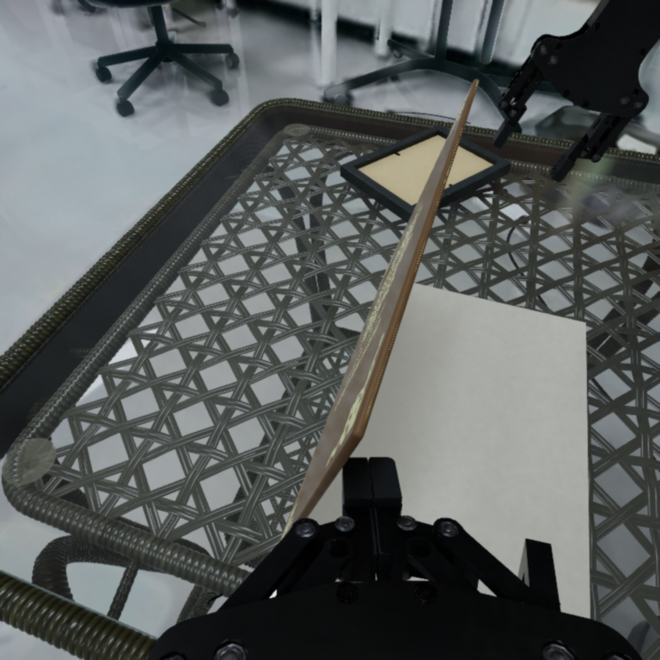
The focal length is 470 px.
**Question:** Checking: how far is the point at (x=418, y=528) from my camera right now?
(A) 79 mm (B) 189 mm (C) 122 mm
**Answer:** C

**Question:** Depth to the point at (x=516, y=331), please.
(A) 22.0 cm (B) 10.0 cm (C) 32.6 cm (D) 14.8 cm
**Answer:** C

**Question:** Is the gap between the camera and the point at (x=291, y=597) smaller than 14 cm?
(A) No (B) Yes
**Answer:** B

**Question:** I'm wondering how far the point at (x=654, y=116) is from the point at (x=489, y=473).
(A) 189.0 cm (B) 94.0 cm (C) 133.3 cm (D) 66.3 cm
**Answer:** A

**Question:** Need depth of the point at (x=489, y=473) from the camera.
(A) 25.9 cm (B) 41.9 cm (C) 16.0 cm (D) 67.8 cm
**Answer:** A

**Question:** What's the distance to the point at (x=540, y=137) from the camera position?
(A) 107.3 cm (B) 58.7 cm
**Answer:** B

